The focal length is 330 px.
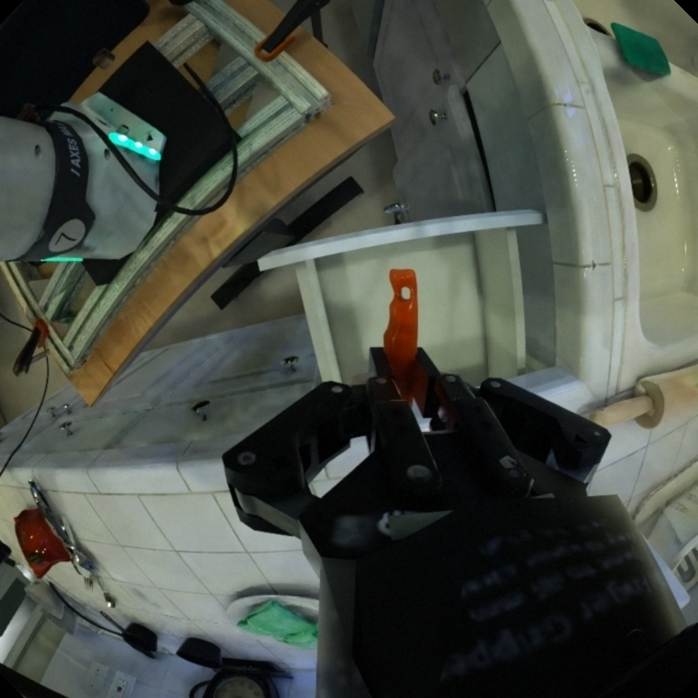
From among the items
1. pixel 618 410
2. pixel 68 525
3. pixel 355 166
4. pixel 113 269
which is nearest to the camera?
pixel 618 410

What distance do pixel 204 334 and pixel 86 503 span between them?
93.2 cm

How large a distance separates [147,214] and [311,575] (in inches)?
18.21

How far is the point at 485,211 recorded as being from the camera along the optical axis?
430mm

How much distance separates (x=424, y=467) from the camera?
0.077m

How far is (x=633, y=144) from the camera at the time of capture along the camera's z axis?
14.16 inches

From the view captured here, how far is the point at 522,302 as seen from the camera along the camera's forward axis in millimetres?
339

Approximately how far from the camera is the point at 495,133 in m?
0.338

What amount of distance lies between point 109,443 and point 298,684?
0.646m

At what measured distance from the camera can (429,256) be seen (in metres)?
0.415

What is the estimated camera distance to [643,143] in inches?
13.99

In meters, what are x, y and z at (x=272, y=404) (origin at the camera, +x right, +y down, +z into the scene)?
(-0.103, 0.075, 0.429)

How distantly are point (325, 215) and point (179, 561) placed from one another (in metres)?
1.031

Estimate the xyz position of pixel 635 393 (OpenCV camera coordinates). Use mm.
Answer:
(333, 52, 277)

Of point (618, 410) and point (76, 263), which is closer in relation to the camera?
point (618, 410)

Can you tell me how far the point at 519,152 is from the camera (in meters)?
0.304
